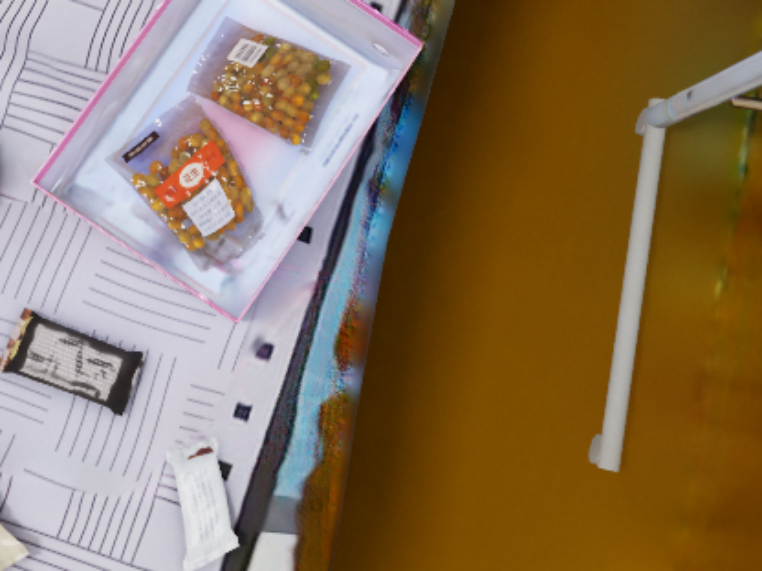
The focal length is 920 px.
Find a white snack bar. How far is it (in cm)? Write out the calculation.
Position in the image: (206, 496)
Edge pixels: (194, 444), (211, 561)
Apparent size = sqrt((211 - 194)**2 + (561 - 444)**2) = 118 px
Actual size ~ 9.9 cm
Distance from the camera = focal length * actual size / apparent size = 920 * 9.9 / 118 = 77.2 cm
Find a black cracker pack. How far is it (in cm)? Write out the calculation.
Position in the image: (30, 355)
Edge pixels: (9, 338), (133, 385)
Apparent size = sqrt((133 - 9)**2 + (385 - 338)**2) = 133 px
Actual size ~ 12.0 cm
Distance from the camera = focal length * actual size / apparent size = 920 * 12.0 / 133 = 83.0 cm
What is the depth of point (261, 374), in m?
0.841
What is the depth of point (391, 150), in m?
0.882
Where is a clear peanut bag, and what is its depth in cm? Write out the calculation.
Position in the image: (189, 171)
Edge pixels: (148, 126), (246, 252)
Apparent size = sqrt((246 - 148)**2 + (252 - 126)**2) = 160 px
Actual size ~ 14.7 cm
Distance from the camera = focal length * actual size / apparent size = 920 * 14.7 / 160 = 84.5 cm
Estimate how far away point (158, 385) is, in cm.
83.6
